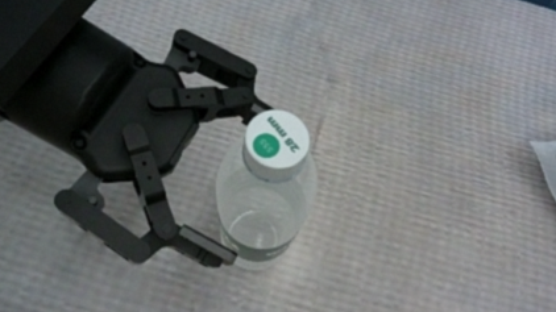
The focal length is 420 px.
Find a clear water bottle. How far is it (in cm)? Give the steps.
Position in the image: (260, 215)
Endpoints: (216, 196), (308, 216)
Apparent size = sqrt((308 - 216)**2 + (216 - 196)**2) = 94 px
Actual size ~ 5.4 cm
Depth = focal length * actual size / apparent size = 420 * 5.4 / 94 = 24.1 cm
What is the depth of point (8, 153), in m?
0.402
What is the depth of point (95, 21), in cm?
47.1
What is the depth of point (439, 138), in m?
0.464
